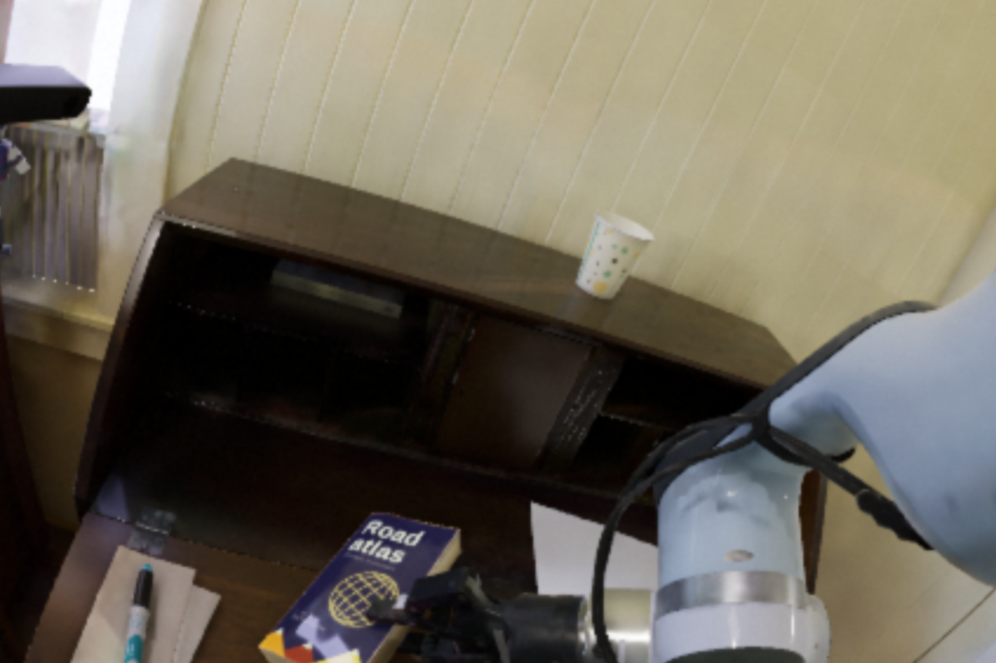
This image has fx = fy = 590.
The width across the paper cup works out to 6.8 cm.
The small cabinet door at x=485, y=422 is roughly 15.1 cm across.
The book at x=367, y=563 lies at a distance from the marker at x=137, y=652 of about 24.1 cm.
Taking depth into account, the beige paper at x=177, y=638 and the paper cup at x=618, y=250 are 70.7 cm apart.
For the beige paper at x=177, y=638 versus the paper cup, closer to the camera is the beige paper.
